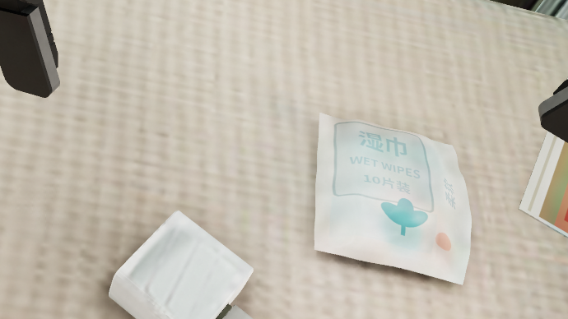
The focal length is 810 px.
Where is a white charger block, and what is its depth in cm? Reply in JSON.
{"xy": [170, 262], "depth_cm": 39.2}
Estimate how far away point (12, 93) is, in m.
0.46
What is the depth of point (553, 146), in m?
0.54
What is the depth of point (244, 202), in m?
0.46
